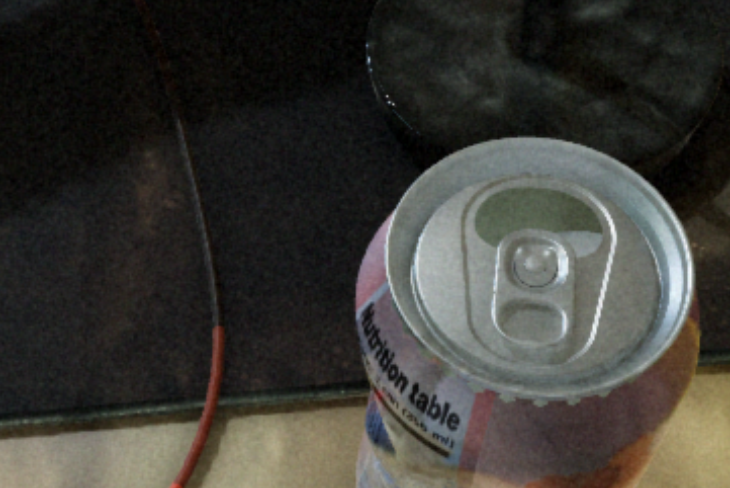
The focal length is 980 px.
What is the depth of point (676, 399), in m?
0.173
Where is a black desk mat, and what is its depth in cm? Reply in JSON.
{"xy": [17, 199], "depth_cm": 33.5}
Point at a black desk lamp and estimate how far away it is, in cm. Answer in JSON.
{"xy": [605, 29], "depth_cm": 34.0}
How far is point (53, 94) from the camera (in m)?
0.362
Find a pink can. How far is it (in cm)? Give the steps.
Pixel: (520, 448)
Edge pixels: (366, 370), (695, 370)
Apparent size = 695 − 366 = 329 px
True size ≈ 5.9 cm
Depth = focal length × true size / apparent size = 980 × 5.9 / 329 = 17.6 cm
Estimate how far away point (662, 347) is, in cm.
16.2
